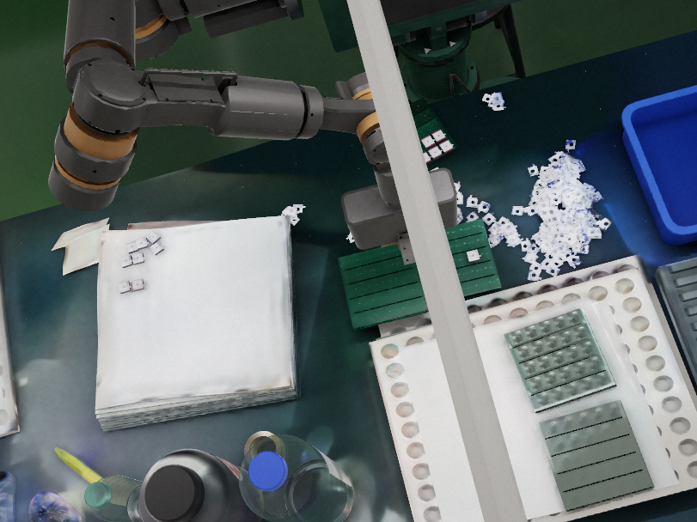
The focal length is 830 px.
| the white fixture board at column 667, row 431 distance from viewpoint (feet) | 3.6 |
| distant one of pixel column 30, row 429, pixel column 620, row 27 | pixel column 620, row 27 |
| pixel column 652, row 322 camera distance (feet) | 3.8 |
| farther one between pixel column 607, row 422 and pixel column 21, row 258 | pixel column 21, row 258 |
